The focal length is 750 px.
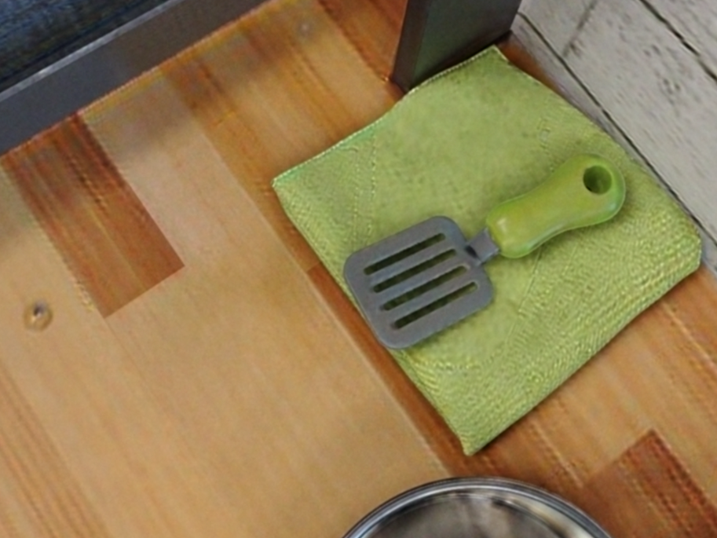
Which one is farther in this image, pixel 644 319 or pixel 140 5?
pixel 140 5

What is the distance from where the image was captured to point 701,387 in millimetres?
241

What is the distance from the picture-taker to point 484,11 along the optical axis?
0.781 feet

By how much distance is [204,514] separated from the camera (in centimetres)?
23.0

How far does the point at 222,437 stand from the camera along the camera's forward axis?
0.235m

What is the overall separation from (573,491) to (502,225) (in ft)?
0.281

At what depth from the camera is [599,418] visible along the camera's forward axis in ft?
0.781

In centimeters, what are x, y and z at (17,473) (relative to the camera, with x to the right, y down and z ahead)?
(-10.2, 6.1, 23.2)

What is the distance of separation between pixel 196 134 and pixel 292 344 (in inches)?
3.13

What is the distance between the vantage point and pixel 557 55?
25.3cm

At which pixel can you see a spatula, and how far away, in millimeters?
(528, 226), 227 millimeters

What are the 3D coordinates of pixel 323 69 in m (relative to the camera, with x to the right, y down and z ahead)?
(-0.012, -0.070, 0.265)

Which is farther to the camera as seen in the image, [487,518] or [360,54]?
[360,54]

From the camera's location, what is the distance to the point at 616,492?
0.233 meters

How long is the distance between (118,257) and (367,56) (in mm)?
110

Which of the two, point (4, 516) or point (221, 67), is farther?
point (221, 67)

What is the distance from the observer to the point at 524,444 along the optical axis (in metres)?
0.236

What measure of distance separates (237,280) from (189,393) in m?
0.038
